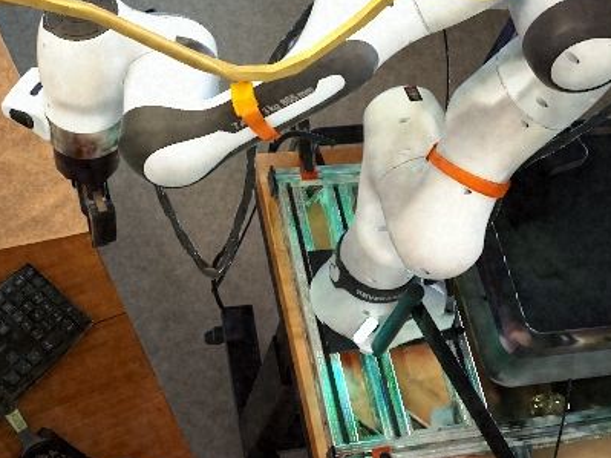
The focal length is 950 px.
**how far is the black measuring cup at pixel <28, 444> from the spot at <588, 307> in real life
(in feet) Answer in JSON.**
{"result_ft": 2.5}

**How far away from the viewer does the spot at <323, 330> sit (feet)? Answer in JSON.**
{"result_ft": 4.6}

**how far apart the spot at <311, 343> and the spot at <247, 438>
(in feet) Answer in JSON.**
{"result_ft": 1.9}

